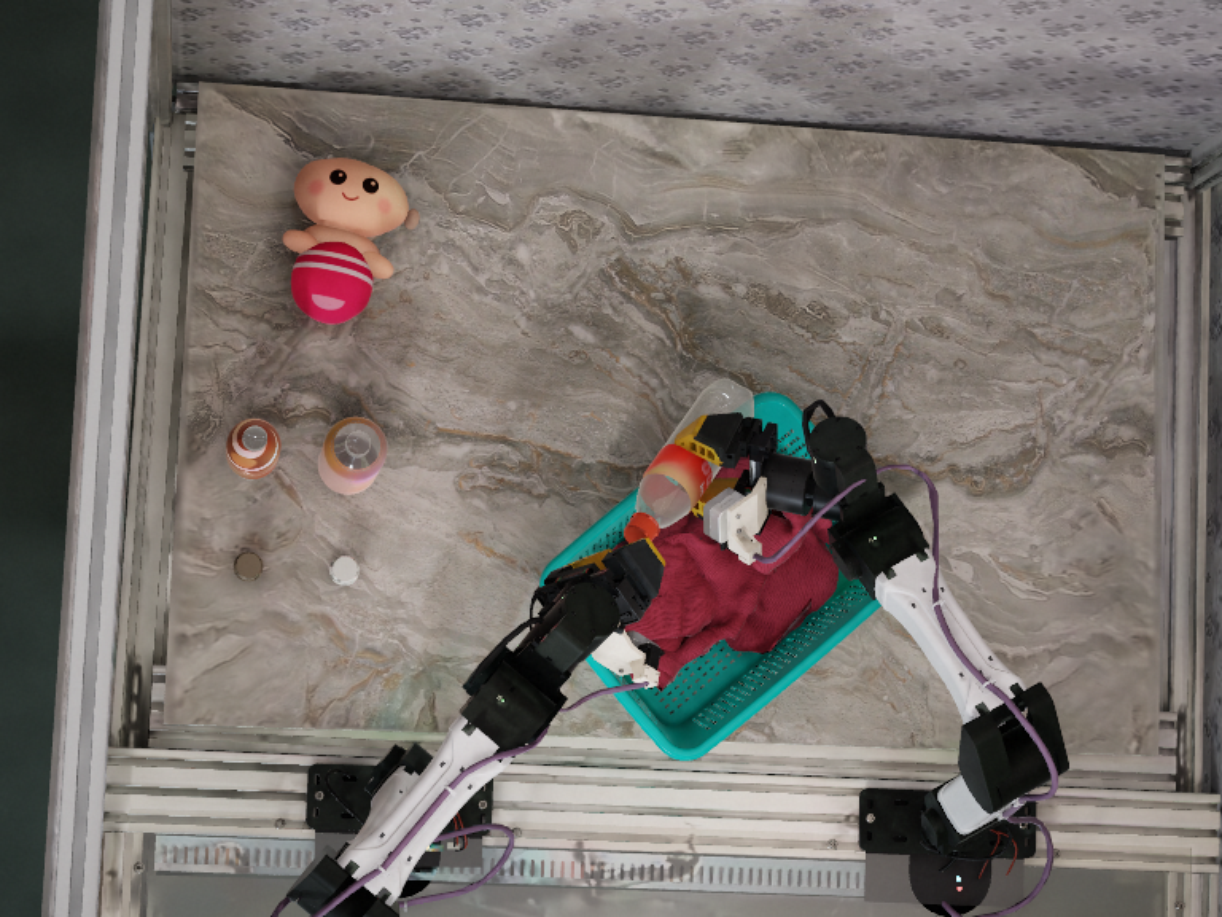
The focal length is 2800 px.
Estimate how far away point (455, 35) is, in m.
2.909
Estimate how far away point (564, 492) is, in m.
3.100
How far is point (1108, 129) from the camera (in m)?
3.190
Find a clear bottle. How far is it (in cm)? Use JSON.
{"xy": [680, 468], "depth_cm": 284.9}
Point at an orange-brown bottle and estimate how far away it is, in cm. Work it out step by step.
Pixel: (260, 444)
Endpoints: (225, 449), (279, 449)
Span in the image = 279 - 225 = 54 px
True span ≈ 5.7 cm
Depth = focal length * true span / span in the image = 2800 * 5.7 / 54 = 295.6 cm
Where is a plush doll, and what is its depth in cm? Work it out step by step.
Pixel: (342, 223)
Endpoints: (300, 310), (374, 167)
Span in the image = sqrt((374 - 300)^2 + (310 - 167)^2) = 161 px
True span ≈ 17.4 cm
Depth = focal length * true span / span in the image = 2800 * 17.4 / 161 = 302.6 cm
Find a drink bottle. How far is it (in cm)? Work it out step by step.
Pixel: (355, 472)
Endpoints: (323, 444), (381, 466)
Span in the image = sqrt((381 - 323)^2 + (466 - 444)^2) = 62 px
True span ≈ 6.5 cm
Depth = focal length * true span / span in the image = 2800 * 6.5 / 62 = 293.5 cm
